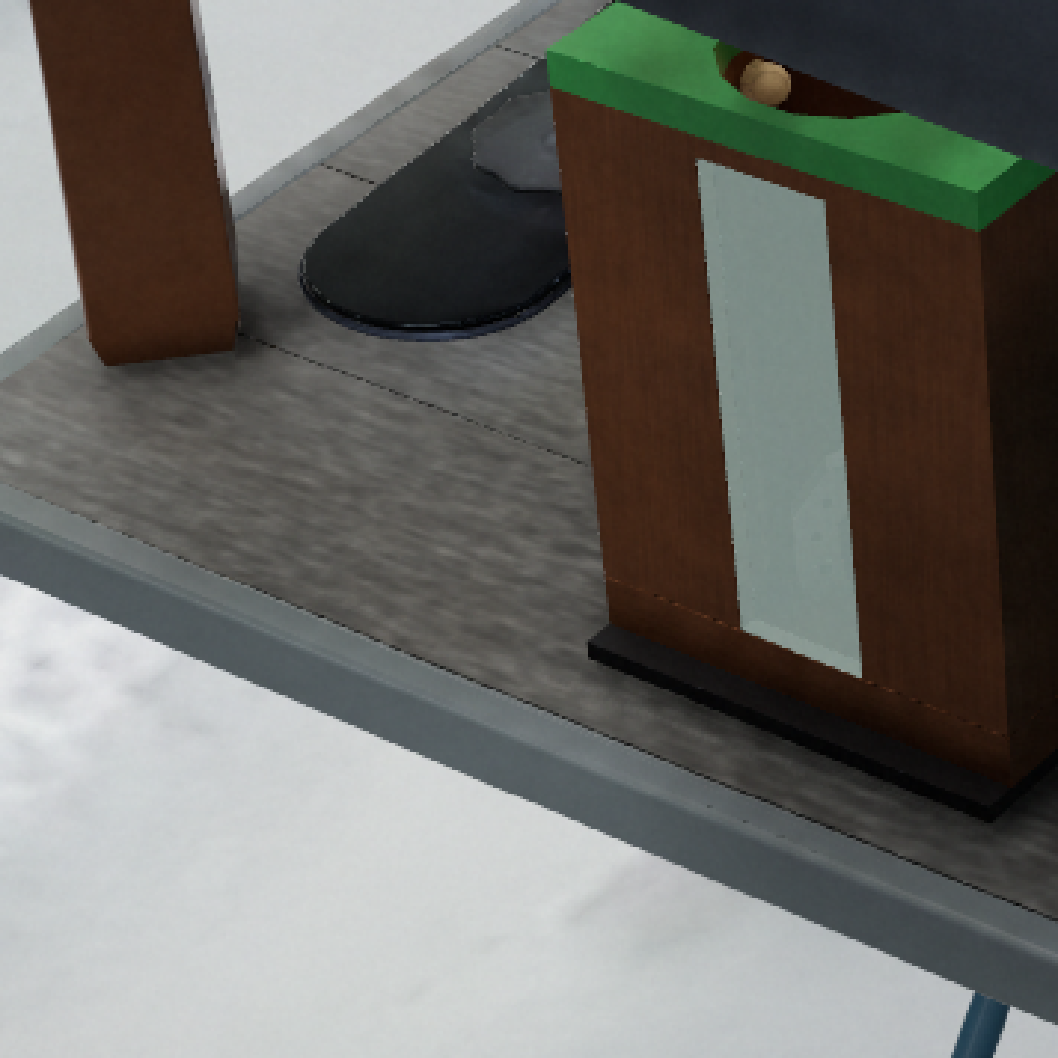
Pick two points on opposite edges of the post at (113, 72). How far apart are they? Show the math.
Real size ≈ 4.5 cm
Edge pixels: (41, 85), (207, 56)
Apparent size = √((207 - 41)² + (85 - 56)²) = 169 px
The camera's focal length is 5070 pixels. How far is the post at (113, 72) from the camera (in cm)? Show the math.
Depth = focal length × real size / apparent size = 5070 × 4.5 / 169 = 135.0 cm
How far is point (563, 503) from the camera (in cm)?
132.7
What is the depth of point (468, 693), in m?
1.26
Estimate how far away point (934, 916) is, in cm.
118.0
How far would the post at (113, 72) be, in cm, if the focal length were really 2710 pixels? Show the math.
Depth = focal length × real size / apparent size = 2710 × 4.5 / 169 = 72.2 cm
